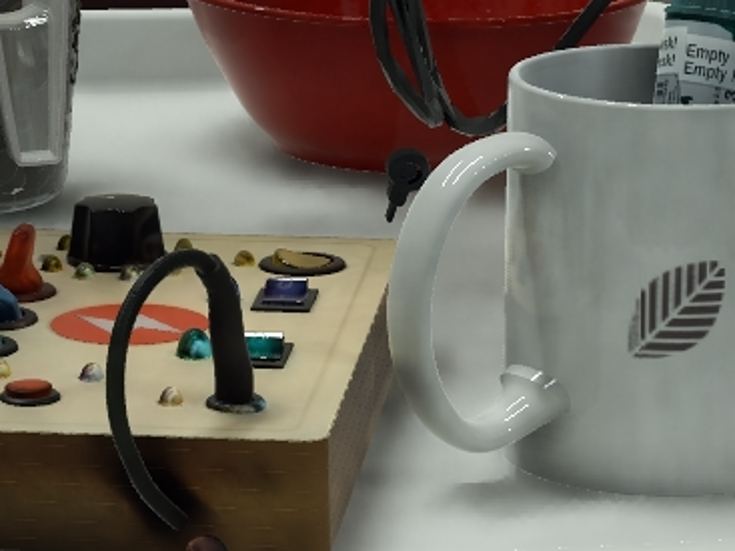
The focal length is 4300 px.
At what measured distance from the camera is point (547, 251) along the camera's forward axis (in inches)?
40.92

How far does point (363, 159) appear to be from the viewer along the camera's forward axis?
1.38 m

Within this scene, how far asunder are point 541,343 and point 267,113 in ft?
1.17

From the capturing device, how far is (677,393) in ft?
3.39

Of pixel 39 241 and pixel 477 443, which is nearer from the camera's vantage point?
pixel 477 443

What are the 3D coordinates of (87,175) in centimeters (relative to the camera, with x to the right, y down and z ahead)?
(-9.0, -3.2, 137.9)

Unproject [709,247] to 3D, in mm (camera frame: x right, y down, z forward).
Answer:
(82, -7, 1025)

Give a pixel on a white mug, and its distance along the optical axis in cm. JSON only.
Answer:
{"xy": [683, 321], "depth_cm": 102.9}

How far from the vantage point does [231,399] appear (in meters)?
1.00

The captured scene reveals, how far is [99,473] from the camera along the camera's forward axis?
0.99 metres

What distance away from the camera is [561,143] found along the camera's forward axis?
3.379 ft

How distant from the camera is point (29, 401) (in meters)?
1.01

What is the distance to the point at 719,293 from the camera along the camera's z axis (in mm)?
1029

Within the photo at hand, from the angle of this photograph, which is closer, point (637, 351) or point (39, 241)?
point (637, 351)

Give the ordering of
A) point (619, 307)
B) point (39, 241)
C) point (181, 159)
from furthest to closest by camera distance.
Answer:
point (181, 159) > point (39, 241) > point (619, 307)

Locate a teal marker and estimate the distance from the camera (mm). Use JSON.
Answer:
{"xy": [705, 73], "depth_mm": 1067}

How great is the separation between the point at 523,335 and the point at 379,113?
1.041 feet

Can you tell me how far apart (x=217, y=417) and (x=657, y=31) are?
0.54 metres

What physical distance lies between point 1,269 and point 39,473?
0.12 m
